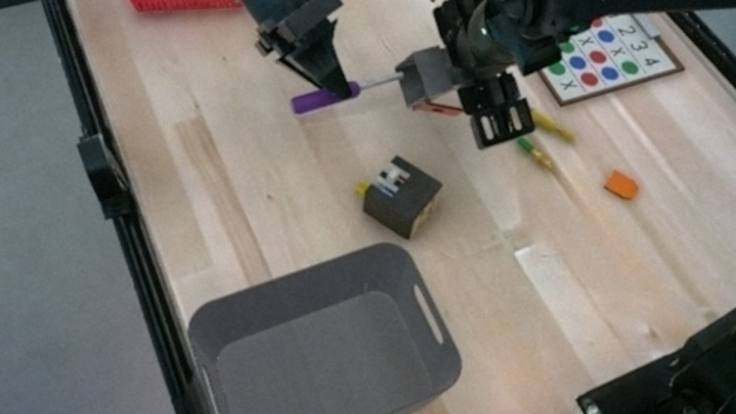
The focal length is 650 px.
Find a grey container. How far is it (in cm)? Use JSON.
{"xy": [310, 395], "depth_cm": 57.7}
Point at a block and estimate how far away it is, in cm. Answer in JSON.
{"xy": [390, 211], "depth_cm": 63.9}
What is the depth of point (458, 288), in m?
0.65
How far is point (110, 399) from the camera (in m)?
1.36
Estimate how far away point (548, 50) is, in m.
0.50
